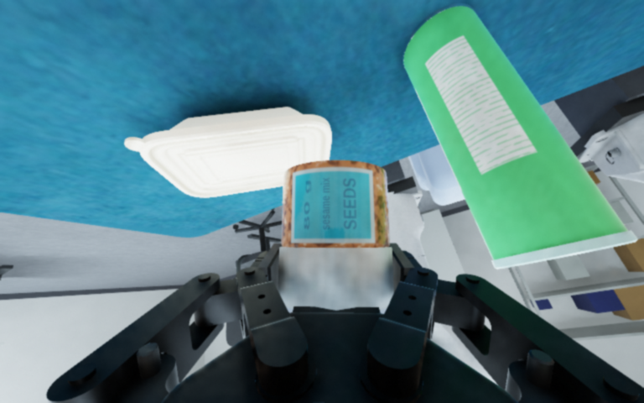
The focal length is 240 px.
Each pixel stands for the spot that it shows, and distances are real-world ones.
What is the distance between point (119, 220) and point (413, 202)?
1.906 ft

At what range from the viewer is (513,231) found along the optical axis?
143mm

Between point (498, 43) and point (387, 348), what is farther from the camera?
point (498, 43)

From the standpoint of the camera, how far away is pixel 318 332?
0.073 m

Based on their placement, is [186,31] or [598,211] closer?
[598,211]

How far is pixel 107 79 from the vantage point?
0.198 metres

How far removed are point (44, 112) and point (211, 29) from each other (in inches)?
6.95

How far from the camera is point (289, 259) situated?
11.9 centimetres

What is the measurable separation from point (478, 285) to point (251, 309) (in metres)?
0.088

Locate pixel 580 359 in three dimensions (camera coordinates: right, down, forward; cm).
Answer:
(6.6, 4.0, 6.1)

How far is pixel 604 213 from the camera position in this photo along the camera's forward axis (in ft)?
0.417

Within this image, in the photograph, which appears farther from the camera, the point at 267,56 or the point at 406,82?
the point at 406,82

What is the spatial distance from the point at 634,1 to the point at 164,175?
0.491 meters

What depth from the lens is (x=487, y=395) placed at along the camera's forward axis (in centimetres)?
5.3

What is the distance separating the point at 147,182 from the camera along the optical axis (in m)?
0.343

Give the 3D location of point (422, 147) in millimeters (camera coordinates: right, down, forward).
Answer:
(168, -91, 399)

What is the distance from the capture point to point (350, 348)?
0.219 feet
